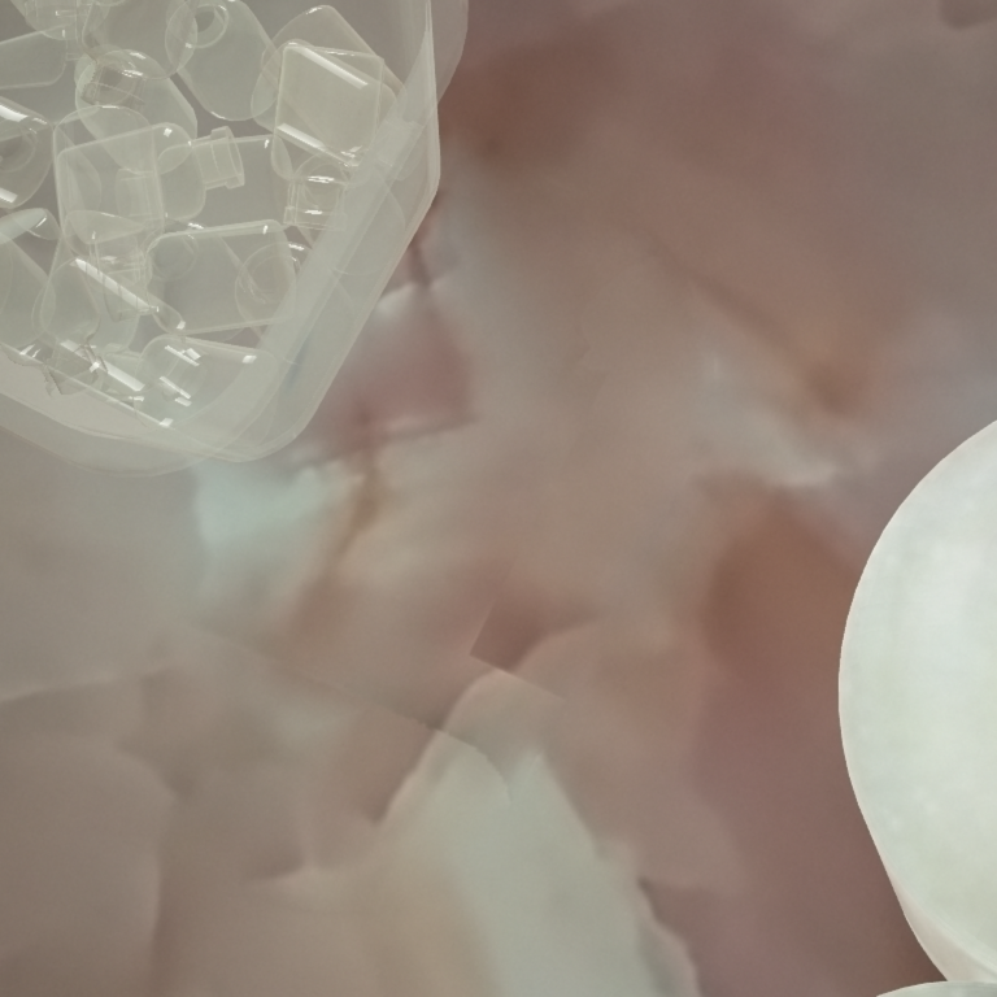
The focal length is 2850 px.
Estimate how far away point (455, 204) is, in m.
0.62
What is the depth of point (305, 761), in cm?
59.5
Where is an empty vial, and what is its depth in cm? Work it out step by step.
Location: (242, 262)
Edges: (192, 229), (205, 332)
Size in pixels = √((205 − 192)² + (332 − 229)²) = 104 px
Real size ≈ 2.0 cm
Depth = focal length × real size / size in pixels = 2850 × 2.0 / 104 = 54.8 cm
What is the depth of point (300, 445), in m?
0.61
